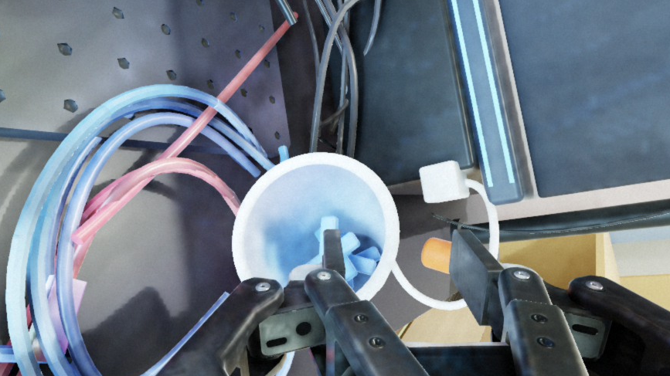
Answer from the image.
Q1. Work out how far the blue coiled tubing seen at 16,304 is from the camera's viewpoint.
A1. 13.1 cm.

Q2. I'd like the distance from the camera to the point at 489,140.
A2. 28.6 cm.

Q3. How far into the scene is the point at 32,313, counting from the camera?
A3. 13.8 cm.

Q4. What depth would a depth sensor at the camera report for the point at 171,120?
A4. 19.8 cm.

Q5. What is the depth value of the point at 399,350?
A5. 8.4 cm.

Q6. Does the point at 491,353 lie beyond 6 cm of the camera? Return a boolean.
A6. True

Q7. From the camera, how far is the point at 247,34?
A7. 26.5 cm.

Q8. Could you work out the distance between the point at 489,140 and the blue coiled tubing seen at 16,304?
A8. 27.5 cm.

